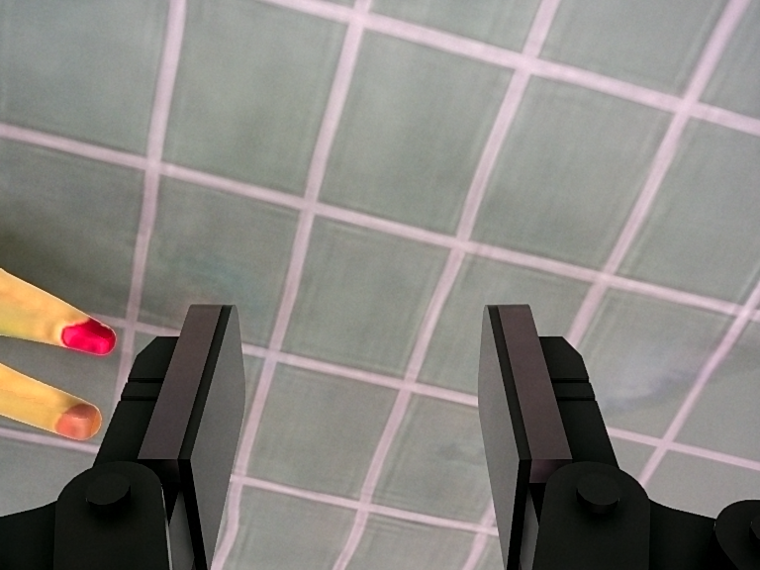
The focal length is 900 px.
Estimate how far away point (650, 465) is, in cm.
26.1
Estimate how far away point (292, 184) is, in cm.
21.4
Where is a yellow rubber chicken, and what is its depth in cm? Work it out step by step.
Pixel: (26, 302)
Endpoints: (39, 342), (61, 299)
Apparent span = sqrt((61 - 39)^2 + (342 - 299)^2) = 48 px
Real span ≈ 1.1 cm
Distance from the camera = focal length * real span / apparent span = 900 * 1.1 / 48 = 20.6 cm
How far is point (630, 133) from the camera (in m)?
0.21
